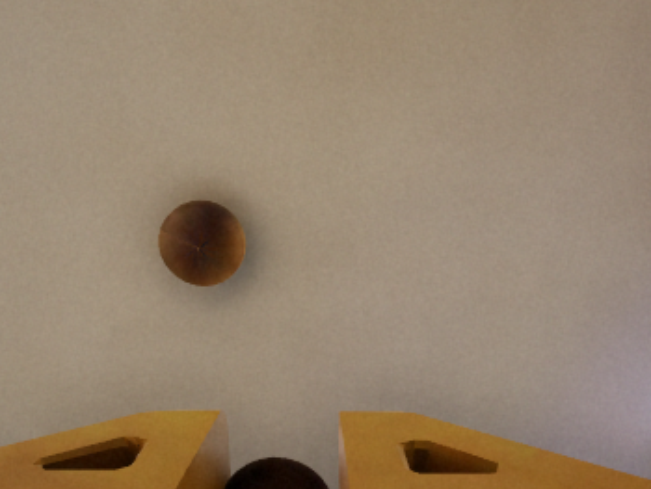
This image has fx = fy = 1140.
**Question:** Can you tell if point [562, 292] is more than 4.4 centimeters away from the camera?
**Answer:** Yep

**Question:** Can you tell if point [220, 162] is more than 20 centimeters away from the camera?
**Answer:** Nope

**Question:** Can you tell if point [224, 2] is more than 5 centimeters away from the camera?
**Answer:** Yep

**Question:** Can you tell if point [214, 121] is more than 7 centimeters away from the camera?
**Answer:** Yep

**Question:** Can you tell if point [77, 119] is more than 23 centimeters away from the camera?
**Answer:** Nope

